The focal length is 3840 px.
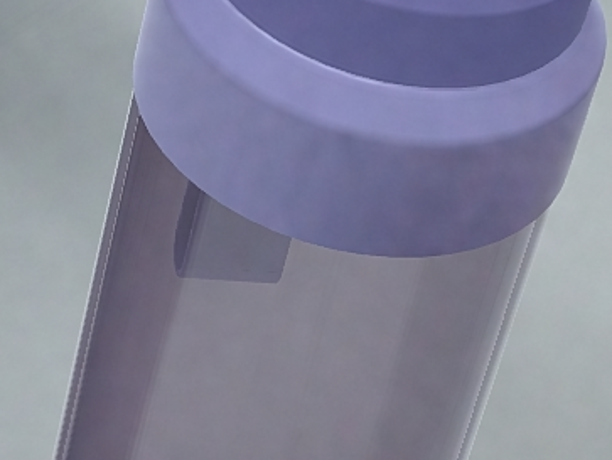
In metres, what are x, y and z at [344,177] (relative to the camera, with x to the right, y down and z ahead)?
(0.005, -0.007, 0.502)

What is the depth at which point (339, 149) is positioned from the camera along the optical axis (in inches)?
19.65

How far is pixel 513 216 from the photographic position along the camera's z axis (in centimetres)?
51.7

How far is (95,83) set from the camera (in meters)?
0.726

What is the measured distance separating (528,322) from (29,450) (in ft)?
0.338

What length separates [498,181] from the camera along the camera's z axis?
50.8cm

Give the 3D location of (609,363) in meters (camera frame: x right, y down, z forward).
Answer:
(0.055, 0.024, 0.696)

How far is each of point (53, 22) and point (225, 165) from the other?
0.768ft

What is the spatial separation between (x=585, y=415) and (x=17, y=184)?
112 mm

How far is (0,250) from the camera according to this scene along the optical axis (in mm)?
685

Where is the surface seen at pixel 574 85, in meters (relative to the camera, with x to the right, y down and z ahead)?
(0.036, -0.019, 0.511)

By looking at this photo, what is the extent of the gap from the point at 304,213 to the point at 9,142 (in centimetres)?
20.9

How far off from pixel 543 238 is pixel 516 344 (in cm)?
3.1

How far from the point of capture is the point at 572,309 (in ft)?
2.313

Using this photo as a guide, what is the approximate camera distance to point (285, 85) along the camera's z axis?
49.8 centimetres

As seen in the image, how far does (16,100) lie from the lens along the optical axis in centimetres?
71.8

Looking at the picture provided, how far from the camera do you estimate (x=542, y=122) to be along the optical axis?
506 millimetres
